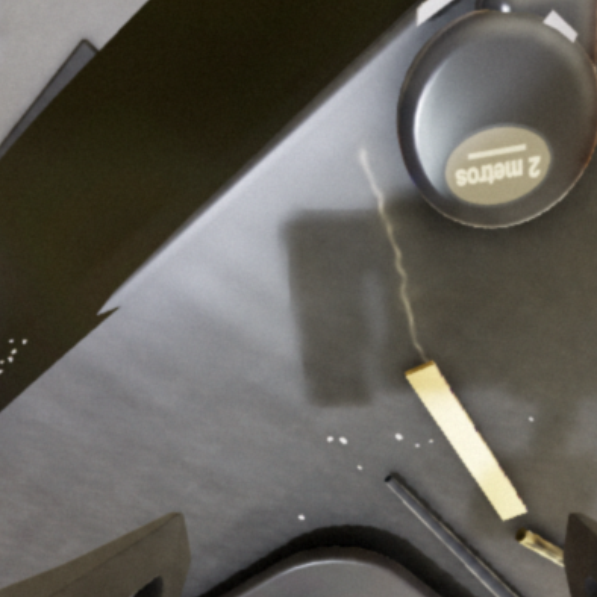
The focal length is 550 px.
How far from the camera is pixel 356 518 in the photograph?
0.735ft

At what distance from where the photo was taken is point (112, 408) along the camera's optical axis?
0.690 feet

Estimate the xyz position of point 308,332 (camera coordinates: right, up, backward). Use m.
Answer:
(0.005, -0.012, -0.187)

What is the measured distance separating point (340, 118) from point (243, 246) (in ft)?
0.156

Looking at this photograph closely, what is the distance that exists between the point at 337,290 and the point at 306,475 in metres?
0.083

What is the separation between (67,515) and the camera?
0.238m

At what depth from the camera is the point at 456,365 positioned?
0.186 metres

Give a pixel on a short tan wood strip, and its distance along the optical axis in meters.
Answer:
[468,438], 0.195 meters

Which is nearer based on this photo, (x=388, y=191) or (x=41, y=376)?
(x=388, y=191)

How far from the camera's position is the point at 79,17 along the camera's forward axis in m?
0.677

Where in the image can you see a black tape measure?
[520,132]

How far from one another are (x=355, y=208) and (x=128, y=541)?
0.352ft

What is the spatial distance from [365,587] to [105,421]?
0.403 feet

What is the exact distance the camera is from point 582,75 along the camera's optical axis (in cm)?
12.4

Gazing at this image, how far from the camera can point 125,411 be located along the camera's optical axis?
0.210 metres

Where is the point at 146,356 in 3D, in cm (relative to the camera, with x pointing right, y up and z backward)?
(-5.0, -2.1, -19.9)

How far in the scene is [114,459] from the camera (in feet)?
0.727
